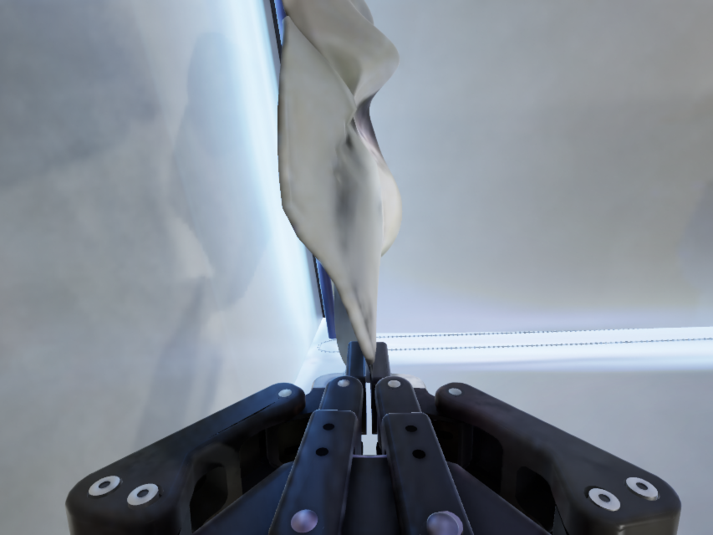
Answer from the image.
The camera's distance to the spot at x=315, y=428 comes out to 8.8cm.
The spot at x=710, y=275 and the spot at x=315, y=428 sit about 55.2cm from each other.
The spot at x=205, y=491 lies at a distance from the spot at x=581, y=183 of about 45.4cm.
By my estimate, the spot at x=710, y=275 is 42.6cm from the camera.
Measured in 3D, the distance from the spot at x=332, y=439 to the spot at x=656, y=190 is 48.1cm.
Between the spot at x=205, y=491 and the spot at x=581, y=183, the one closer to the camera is the spot at x=205, y=491.
